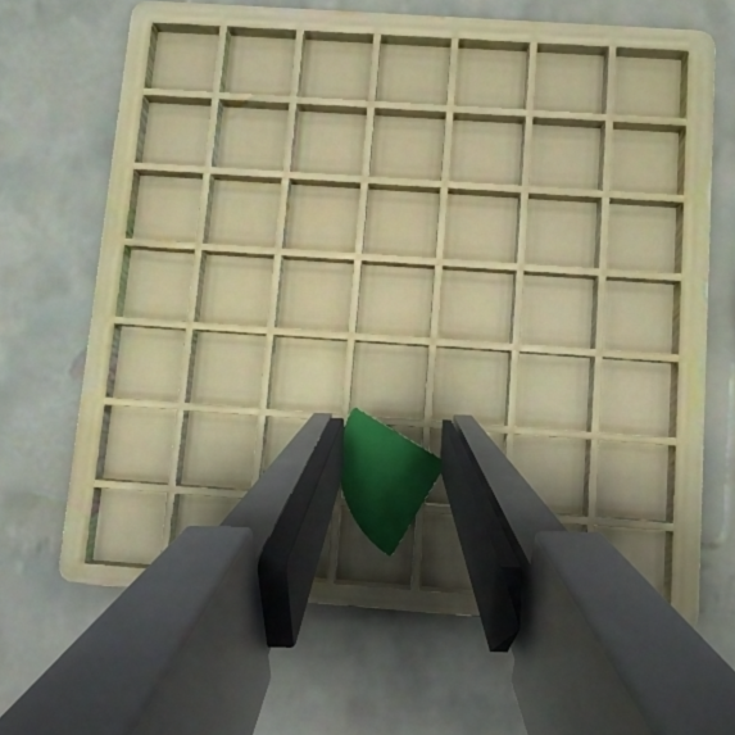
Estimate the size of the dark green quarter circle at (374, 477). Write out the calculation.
Real span ≈ 2.2 cm
Endpoints: (352, 515), (401, 433)
Span in the image = √((401 - 352)² + (515 - 433)²) = 96 px
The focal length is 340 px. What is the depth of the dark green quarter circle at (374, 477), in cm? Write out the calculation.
Depth = focal length · real span / span in the image = 340 · 2.2 / 96 = 7.8 cm
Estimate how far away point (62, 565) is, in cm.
11.9
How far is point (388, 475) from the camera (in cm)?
7.8
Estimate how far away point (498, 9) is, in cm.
13.6
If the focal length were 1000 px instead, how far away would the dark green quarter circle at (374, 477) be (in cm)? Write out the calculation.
Depth = focal length · real span / span in the image = 1000 · 2.2 / 96 = 22.9 cm
